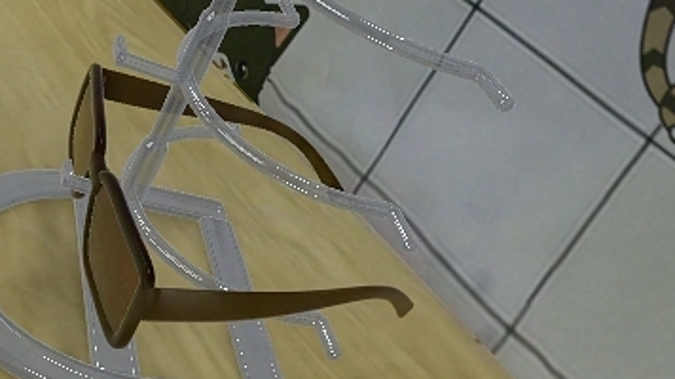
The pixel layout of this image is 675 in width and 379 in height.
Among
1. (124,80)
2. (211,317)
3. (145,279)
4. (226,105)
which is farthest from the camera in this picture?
(226,105)

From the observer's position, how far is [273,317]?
31.6cm

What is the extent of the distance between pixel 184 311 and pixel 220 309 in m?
0.014

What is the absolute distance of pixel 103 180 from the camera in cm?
31.6

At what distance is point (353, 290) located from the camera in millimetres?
334

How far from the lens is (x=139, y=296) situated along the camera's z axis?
0.278 meters

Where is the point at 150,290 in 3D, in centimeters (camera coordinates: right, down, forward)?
(-6.2, 3.3, 27.7)

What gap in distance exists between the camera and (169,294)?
281mm

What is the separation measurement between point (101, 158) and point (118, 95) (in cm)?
7.0

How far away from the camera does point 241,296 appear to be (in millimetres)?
299

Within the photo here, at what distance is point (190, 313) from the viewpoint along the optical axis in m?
0.291

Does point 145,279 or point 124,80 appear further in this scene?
point 124,80

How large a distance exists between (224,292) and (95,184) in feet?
0.230

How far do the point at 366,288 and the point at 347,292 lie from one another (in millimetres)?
11

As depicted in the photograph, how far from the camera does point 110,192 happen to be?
1.010ft

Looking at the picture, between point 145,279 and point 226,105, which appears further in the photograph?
point 226,105

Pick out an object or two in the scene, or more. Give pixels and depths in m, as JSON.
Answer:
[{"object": "brown plastic frame glasses", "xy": [112, 264], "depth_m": 0.302}, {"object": "clear plastic display rack", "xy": [162, 199], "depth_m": 0.426}]

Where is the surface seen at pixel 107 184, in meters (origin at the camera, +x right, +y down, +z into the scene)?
(-0.086, -0.001, 0.312)
